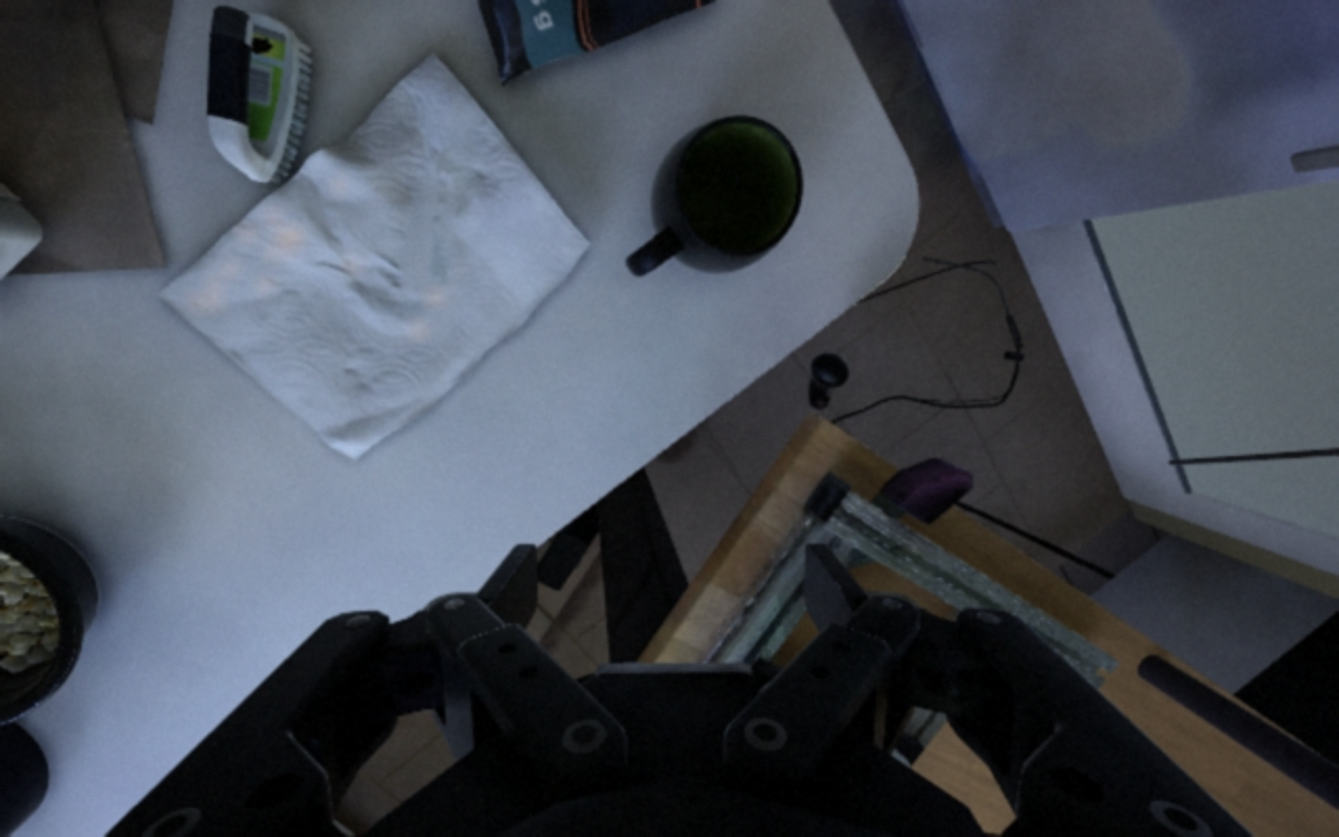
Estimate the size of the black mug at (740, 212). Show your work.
Real span ~ 10.2 cm
Opposite edges: (653, 182), (788, 229)
Apparent span = sqrt((788 - 653)**2 + (229 - 182)**2) = 143 px
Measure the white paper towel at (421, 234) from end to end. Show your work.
Real span ~ 27.8 cm
Opposite edges: (258, 382), (514, 151)
Apparent span = sqrt((514 - 258)**2 + (382 - 151)**2) = 345 px
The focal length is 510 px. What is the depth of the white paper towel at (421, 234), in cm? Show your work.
Depth = focal length * real span / apparent span = 510 * 27.8 / 345 = 41.1 cm
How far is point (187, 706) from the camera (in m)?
0.464
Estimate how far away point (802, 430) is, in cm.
46.1
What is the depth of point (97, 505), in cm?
41.5
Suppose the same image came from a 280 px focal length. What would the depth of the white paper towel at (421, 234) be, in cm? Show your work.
Depth = focal length * real span / apparent span = 280 * 27.8 / 345 = 22.6 cm
